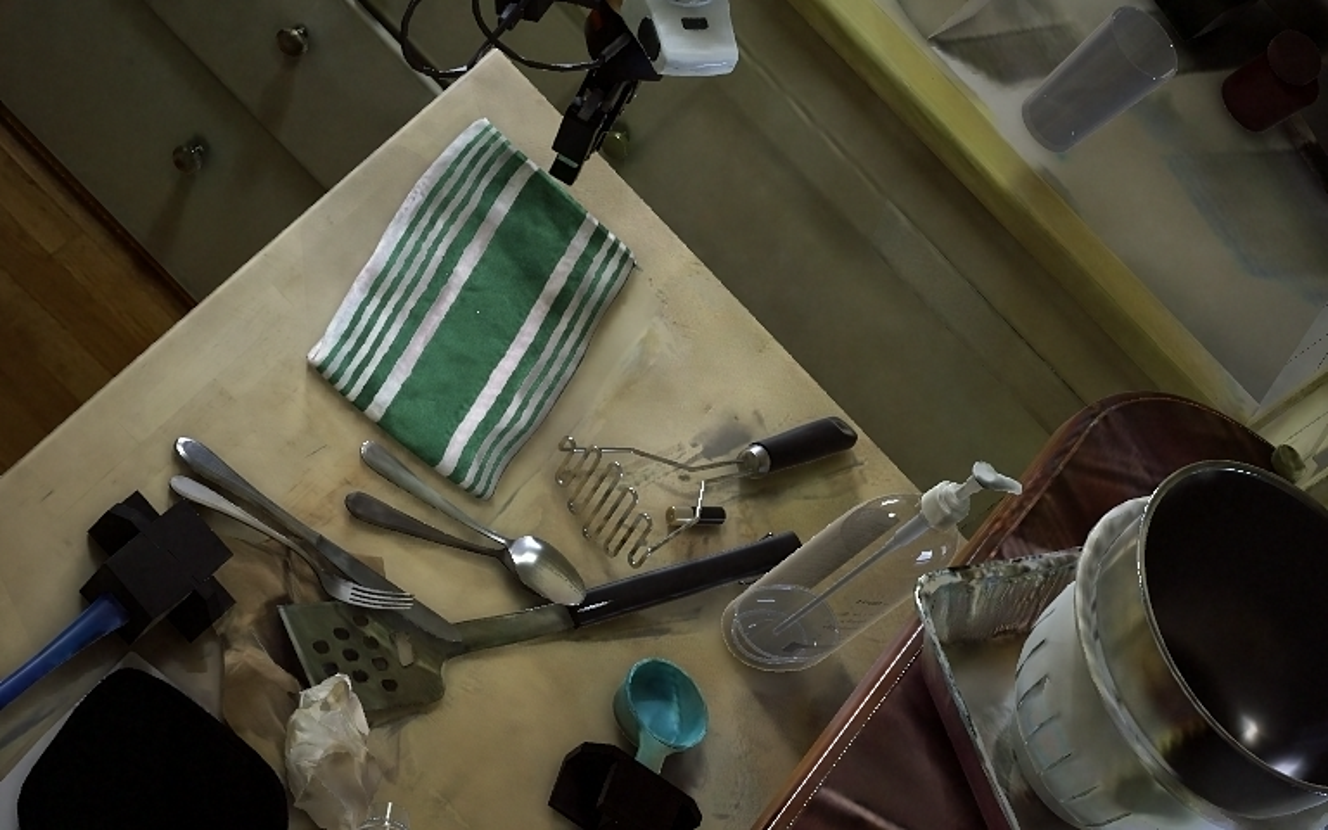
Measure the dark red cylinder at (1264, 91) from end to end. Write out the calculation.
Actual size ≈ 10.2 cm
Edges: (1232, 116), (1319, 51)
Apparent size = √((1319 − 1232)² + (116 − 51)²) = 109 px
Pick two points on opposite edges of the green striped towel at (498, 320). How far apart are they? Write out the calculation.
Actual size ≈ 18.2 cm
Edges: (380, 239), (574, 373)
Apparent size = √((574 − 380)² + (373 − 239)²) = 236 px
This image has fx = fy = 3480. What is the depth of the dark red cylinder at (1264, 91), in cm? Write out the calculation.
Distance from the camera = focal length × actual size ÷ apparent size = 3480 × 10.2 ÷ 109 = 325.7 cm
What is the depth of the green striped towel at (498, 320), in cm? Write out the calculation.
Distance from the camera = focal length × actual size ÷ apparent size = 3480 × 18.2 ÷ 236 = 268.4 cm
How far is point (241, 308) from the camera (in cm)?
250.8
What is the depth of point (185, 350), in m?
2.460
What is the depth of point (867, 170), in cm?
317.5
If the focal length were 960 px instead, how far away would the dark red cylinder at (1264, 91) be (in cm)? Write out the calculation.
Distance from the camera = focal length × actual size ÷ apparent size = 960 × 10.2 ÷ 109 = 89.8 cm
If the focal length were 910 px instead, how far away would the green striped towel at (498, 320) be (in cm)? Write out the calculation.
Distance from the camera = focal length × actual size ÷ apparent size = 910 × 18.2 ÷ 236 = 70.2 cm
